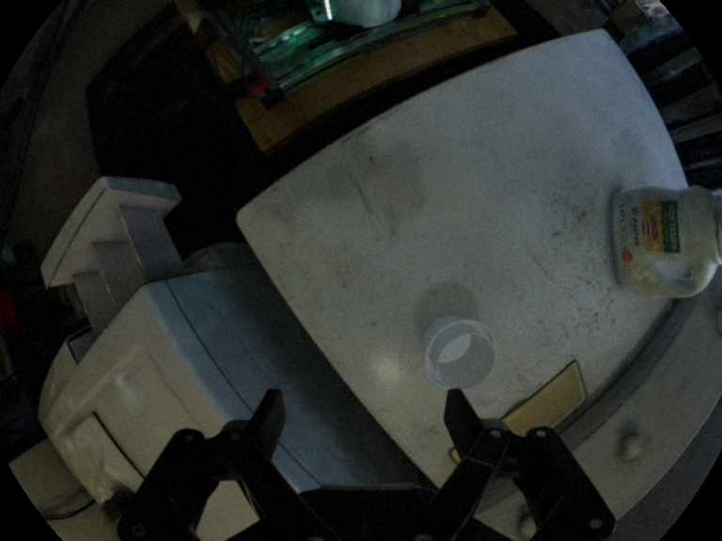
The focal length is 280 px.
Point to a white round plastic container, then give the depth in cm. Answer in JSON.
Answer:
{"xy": [451, 355], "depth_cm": 29.2}

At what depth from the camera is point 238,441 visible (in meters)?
0.082

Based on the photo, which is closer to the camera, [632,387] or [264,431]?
[264,431]

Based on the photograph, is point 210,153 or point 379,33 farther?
point 210,153

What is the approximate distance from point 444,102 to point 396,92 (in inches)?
43.22

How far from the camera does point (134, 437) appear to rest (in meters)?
0.234

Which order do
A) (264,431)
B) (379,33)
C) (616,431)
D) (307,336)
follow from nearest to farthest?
(264,431), (616,431), (379,33), (307,336)

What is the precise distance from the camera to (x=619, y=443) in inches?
8.55

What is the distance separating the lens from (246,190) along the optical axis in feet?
3.616

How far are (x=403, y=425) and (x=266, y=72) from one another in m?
0.570

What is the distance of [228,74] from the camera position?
401 mm

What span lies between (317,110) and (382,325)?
36.5 centimetres

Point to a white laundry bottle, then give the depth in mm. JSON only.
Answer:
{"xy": [638, 223], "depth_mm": 220}

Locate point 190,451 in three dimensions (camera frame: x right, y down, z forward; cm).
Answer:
(-6.1, 6.5, 7.2)

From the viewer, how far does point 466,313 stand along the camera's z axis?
0.291 metres

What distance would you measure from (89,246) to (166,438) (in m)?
0.278

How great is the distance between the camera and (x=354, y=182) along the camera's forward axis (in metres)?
0.278

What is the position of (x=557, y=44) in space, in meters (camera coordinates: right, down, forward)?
(0.300, -0.344, 0.244)

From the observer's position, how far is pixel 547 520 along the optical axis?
41 millimetres
